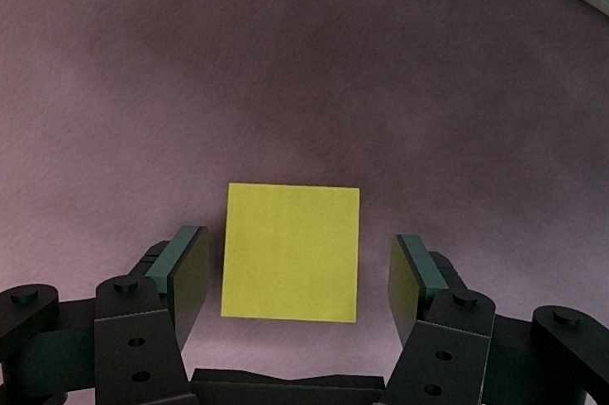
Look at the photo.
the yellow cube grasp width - 3.5 cm
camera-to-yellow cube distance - 13.7 cm
